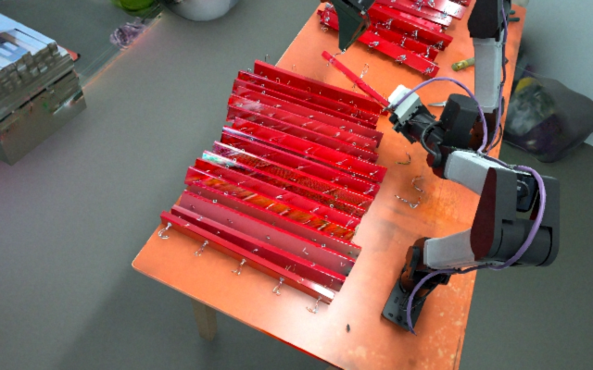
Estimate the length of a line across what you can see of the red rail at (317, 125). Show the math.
Real span ~ 40.3 cm
Endpoints: (228, 100), (376, 143)
Span in the image = sqrt((376 - 228)**2 + (143 - 100)**2) = 154 px
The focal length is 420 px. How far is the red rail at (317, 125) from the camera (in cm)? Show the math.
Distance from the camera = focal length * real span / span in the image = 420 * 40.3 / 154 = 109.9 cm
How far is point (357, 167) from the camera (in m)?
1.05
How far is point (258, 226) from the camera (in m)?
0.91
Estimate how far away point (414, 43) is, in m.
1.34
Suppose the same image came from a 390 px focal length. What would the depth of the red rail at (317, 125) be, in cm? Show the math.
Distance from the camera = focal length * real span / span in the image = 390 * 40.3 / 154 = 102.1 cm
